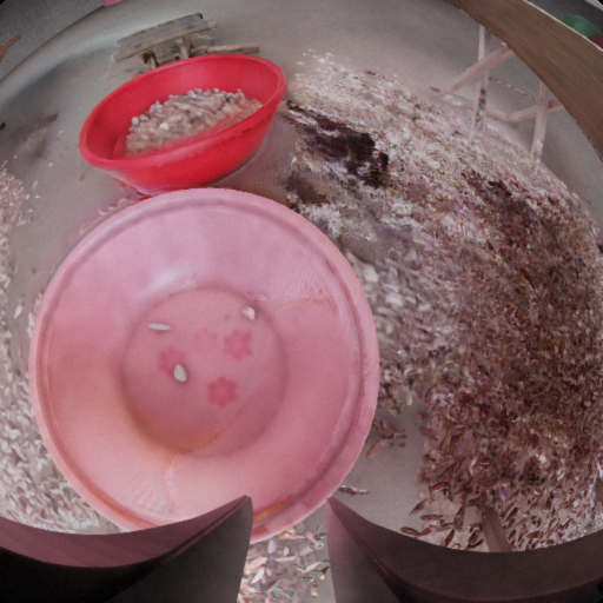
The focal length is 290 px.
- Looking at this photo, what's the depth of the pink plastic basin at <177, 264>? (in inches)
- 14.2 in.
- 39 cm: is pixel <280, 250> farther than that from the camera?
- No.
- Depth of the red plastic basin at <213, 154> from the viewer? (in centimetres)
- 34.8 cm.
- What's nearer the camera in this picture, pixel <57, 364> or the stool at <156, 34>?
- Pixel <57, 364>.
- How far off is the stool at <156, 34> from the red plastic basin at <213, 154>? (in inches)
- 21.8 in.
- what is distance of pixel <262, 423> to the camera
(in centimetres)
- 33.4 cm.
